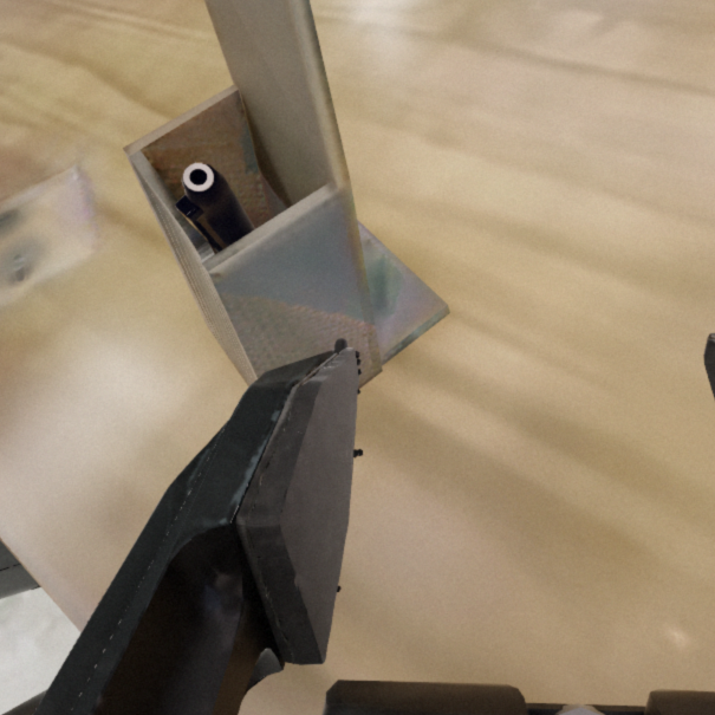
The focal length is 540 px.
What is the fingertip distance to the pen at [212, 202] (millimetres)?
That's about 87 mm.
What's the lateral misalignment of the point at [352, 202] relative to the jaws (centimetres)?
Estimate: 4.6 cm left.
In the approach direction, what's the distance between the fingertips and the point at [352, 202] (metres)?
The point at [352, 202] is 0.080 m ahead.
